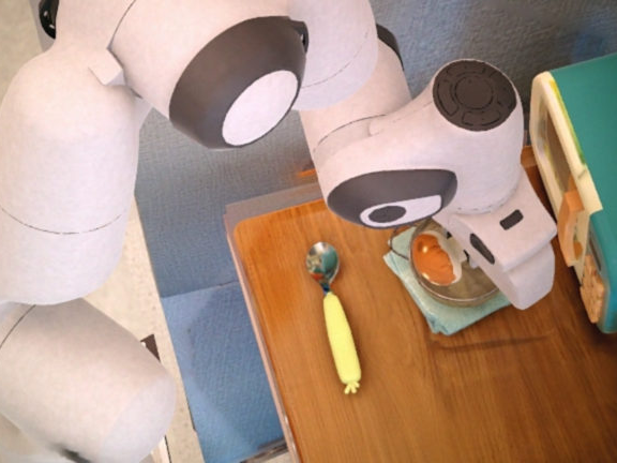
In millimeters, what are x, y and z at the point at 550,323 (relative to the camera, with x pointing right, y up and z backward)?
(224, -85, -2438)

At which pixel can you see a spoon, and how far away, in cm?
(319,270), 246.4 cm

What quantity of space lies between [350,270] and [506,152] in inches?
12.58

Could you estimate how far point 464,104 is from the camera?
7.089 ft

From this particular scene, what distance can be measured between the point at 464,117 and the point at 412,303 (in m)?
0.339

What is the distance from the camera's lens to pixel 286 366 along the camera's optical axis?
2430 mm

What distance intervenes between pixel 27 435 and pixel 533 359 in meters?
0.567

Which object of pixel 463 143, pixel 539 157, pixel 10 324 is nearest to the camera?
pixel 10 324

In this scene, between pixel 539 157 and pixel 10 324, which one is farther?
pixel 539 157

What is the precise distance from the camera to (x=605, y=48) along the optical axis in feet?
8.400

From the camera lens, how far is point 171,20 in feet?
5.961

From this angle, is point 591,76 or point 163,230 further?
point 163,230

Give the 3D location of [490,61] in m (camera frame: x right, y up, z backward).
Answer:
(0.176, 0.164, -2.544)

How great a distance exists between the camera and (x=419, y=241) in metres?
2.401

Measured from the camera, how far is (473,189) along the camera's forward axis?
7.328 ft

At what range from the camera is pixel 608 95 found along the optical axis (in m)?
2.361

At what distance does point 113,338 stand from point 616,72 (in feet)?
1.973

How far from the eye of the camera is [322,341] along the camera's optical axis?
243.9 centimetres
